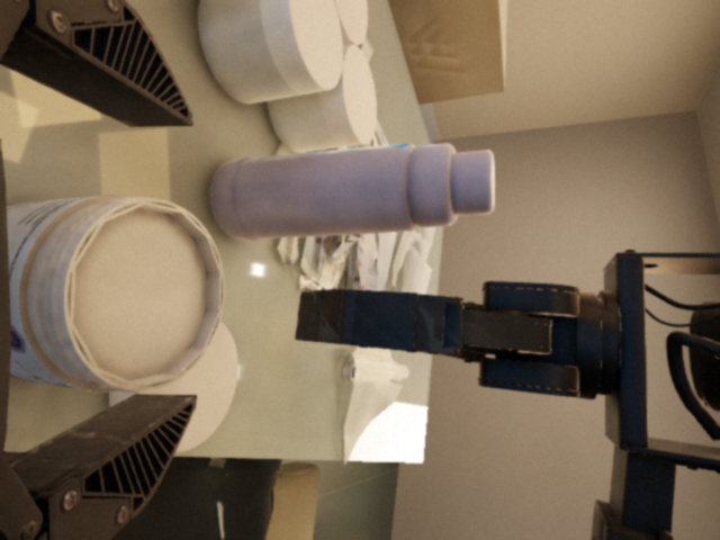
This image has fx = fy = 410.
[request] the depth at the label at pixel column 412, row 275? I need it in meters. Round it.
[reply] Its depth is about 0.92 meters.
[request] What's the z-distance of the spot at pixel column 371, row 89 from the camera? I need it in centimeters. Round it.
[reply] The camera is 48 centimeters from the spot at pixel column 371, row 89.
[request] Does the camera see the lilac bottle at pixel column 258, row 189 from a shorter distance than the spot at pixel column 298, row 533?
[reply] Yes
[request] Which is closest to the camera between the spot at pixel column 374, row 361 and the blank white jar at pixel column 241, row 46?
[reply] The closer one is the blank white jar at pixel column 241, row 46.
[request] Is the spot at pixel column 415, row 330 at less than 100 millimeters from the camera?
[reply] No
